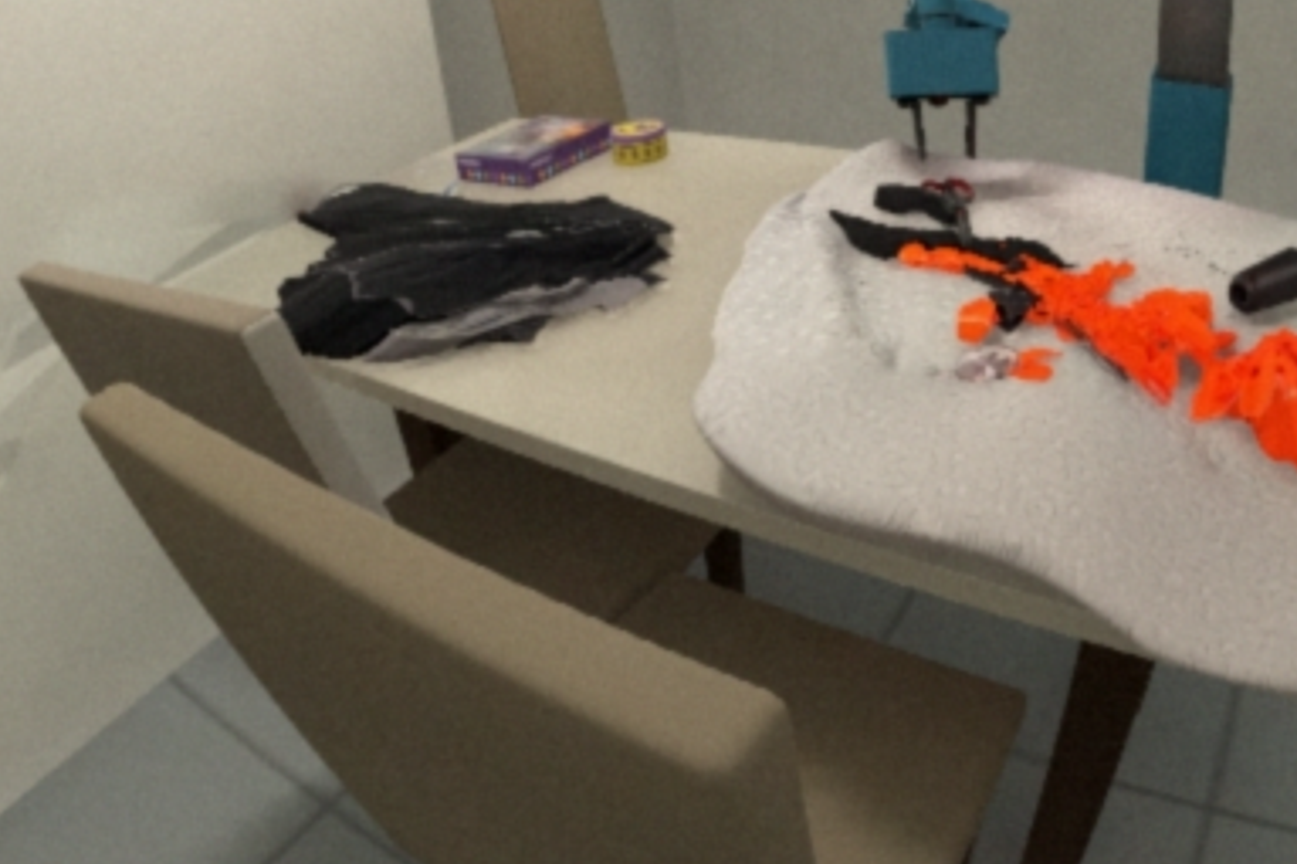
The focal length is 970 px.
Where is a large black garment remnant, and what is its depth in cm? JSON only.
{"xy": [330, 306], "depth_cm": 107.4}
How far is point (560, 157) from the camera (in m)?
1.530
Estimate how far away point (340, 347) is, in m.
1.056
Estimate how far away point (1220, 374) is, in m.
0.806
